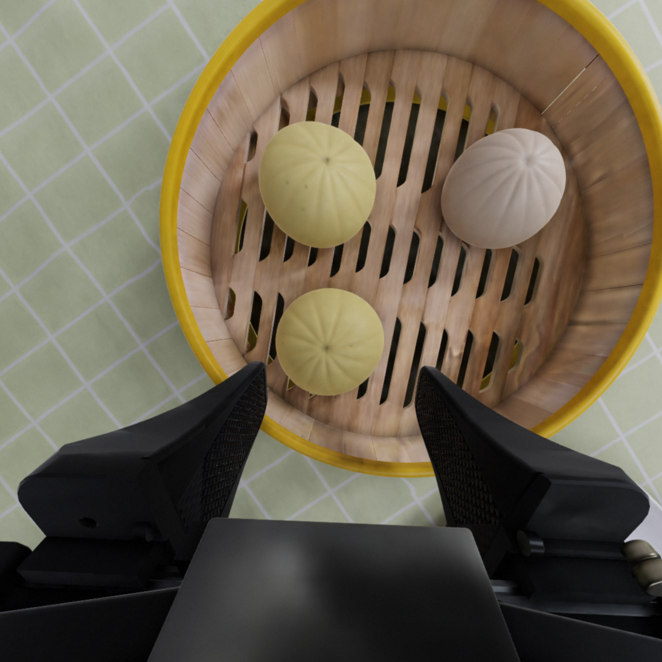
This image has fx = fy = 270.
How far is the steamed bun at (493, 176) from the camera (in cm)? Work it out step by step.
True size ~ 5.0 cm
Endpoints: (468, 148), (539, 230)
Size in pixels = sqrt((539 - 468)**2 + (230 - 148)**2) = 108 px
Distance = focal length * true size / size in pixels = 270 * 5.0 / 108 = 12.5 cm
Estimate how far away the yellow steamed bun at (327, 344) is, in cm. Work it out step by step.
True size ~ 5.2 cm
Endpoints: (304, 390), (353, 293)
Size in pixels = sqrt((353 - 304)**2 + (390 - 293)**2) = 109 px
Distance = focal length * true size / size in pixels = 270 * 5.2 / 109 = 12.9 cm
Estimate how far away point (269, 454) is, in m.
0.191
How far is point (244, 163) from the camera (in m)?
0.148
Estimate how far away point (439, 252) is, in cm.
17.8
